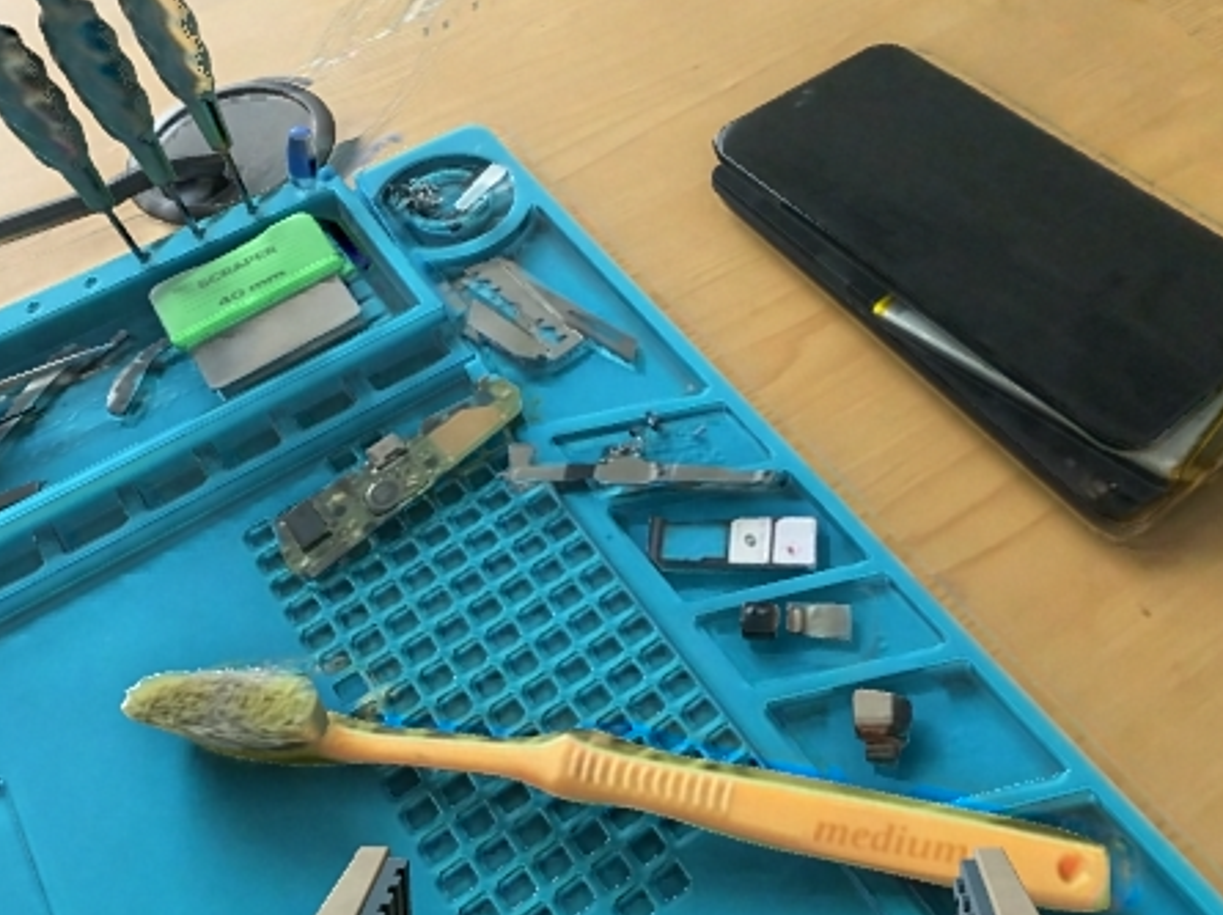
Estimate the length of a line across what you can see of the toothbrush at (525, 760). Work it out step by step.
Actual span ≈ 19.1 cm
Opposite edges: (129, 686), (1110, 870)
Apparent span = sqrt((1110 - 129)^2 + (870 - 686)^2) = 998 px
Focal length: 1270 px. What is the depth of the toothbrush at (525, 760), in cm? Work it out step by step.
Depth = focal length * actual span / apparent span = 1270 * 19.1 / 998 = 24.3 cm
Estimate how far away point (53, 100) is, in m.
0.29
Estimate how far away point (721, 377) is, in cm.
31.7
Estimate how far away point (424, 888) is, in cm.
24.0
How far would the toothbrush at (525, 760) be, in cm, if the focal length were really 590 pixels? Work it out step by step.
Depth = focal length * actual span / apparent span = 590 * 19.1 / 998 = 11.3 cm
